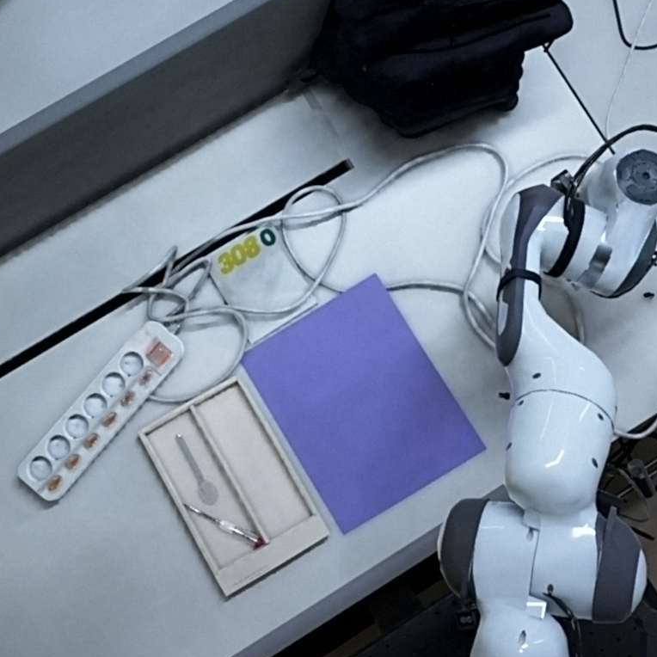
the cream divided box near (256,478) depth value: 168 cm
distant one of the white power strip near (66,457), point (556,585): the white power strip near (66,457)
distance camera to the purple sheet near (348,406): 170 cm
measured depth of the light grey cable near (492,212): 171 cm
